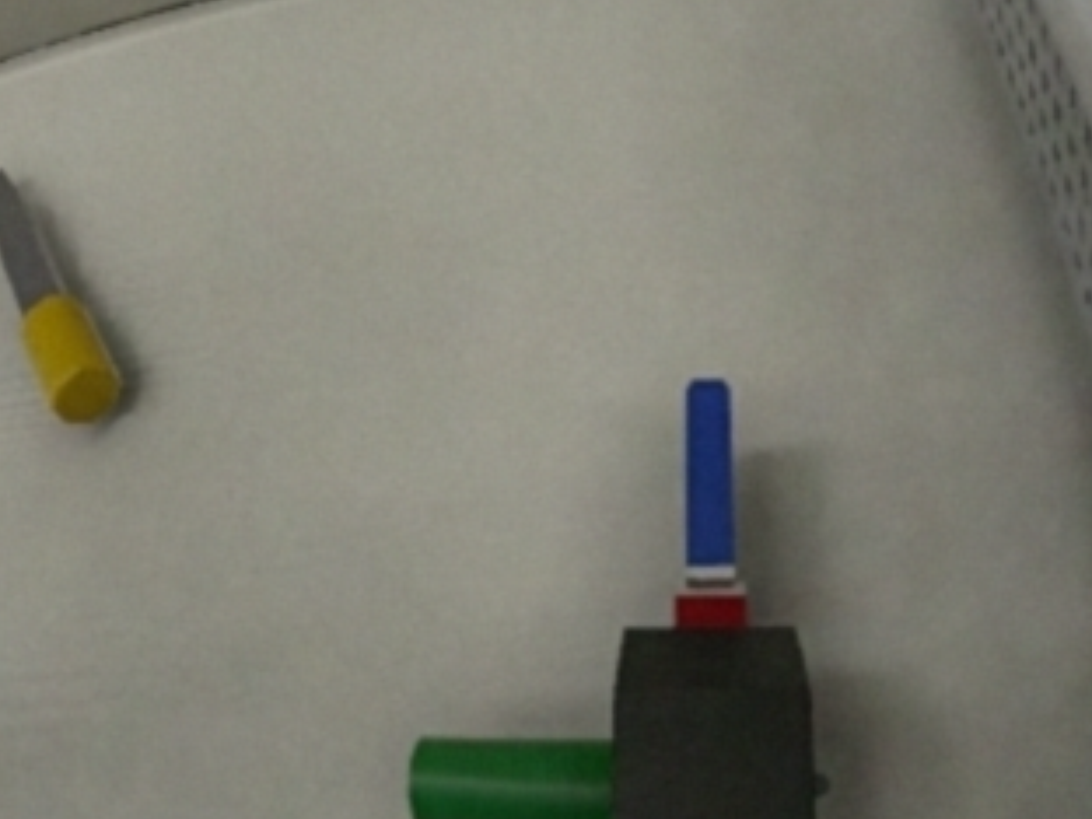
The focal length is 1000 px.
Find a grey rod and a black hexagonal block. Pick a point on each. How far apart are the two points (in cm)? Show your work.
Grey rod: pixel (71, 390), depth: about 20.2 cm
Black hexagonal block: pixel (708, 761), depth: about 13.6 cm
Offset in the image plane: about 16.1 cm
Depth offset = 20.2 - 13.6 = 6.6 cm
Distance = sqrt(offset in the image plane^2 + depth offset^2) = sqrt(16.1^2 + 6.6^2) = 17.4 cm
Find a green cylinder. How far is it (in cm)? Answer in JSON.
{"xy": [484, 789], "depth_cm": 15.2}
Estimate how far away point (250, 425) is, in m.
0.215
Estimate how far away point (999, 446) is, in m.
0.210
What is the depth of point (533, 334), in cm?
22.3
